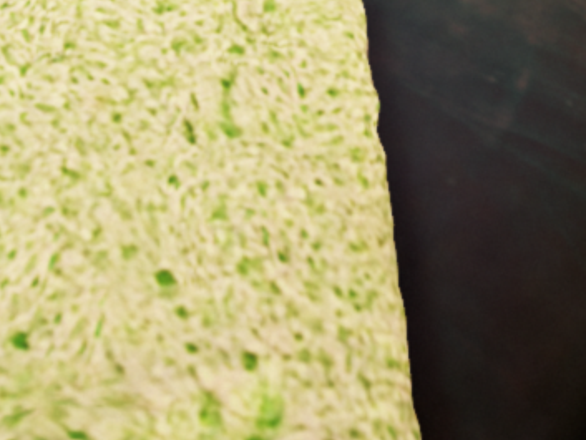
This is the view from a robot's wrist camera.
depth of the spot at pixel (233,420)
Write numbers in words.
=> Ninety millimetres.
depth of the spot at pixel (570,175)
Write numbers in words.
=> One hundred forty-four millimetres.
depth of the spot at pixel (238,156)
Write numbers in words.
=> One hundred seven millimetres.
